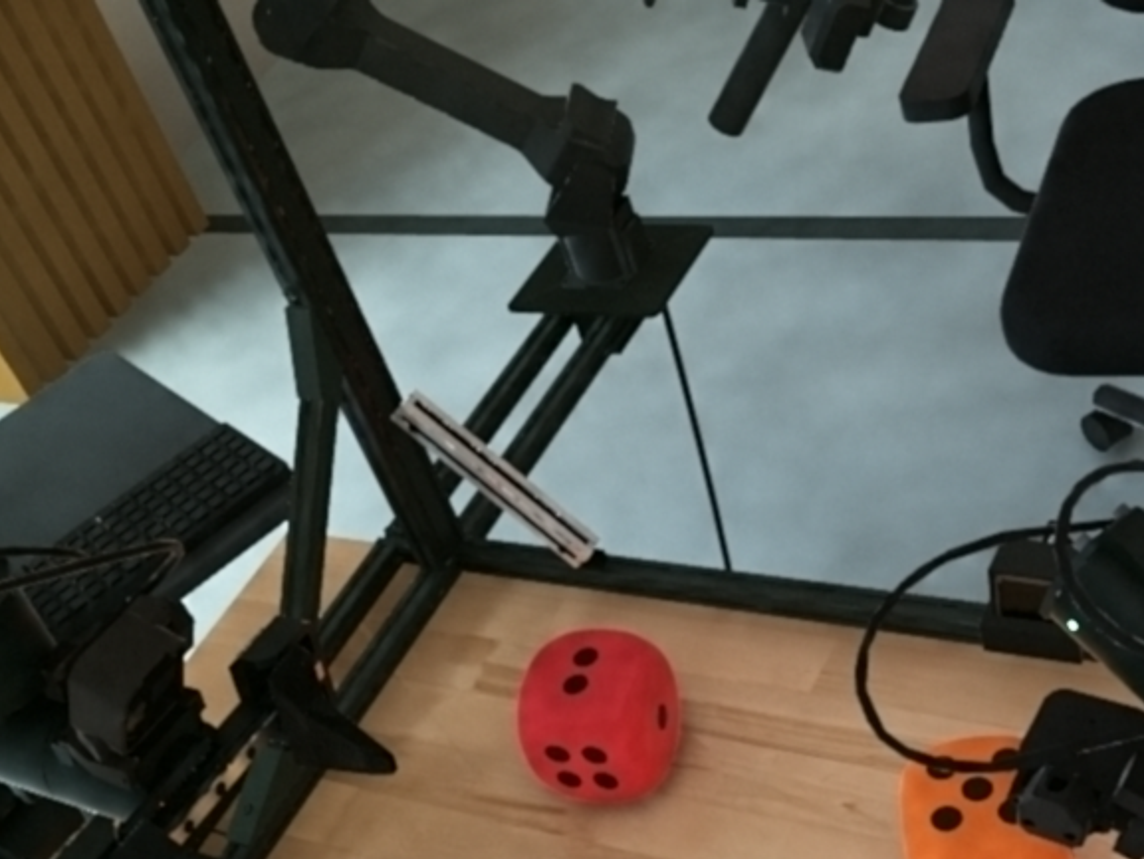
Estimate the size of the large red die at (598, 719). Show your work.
Real size ≈ 10.5 cm
Edges: (598, 629), (598, 800)
Size in the image = 800 − 629 = 171 px
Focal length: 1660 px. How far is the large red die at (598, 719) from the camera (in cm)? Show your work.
Distance = focal length × real size / size in the image = 1660 × 10.5 / 171 = 101.9 cm
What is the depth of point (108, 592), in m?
1.607
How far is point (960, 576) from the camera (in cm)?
211.4
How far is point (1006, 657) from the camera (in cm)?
100.7
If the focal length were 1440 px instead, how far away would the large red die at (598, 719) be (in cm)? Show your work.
Distance = focal length × real size / size in the image = 1440 × 10.5 / 171 = 88.4 cm
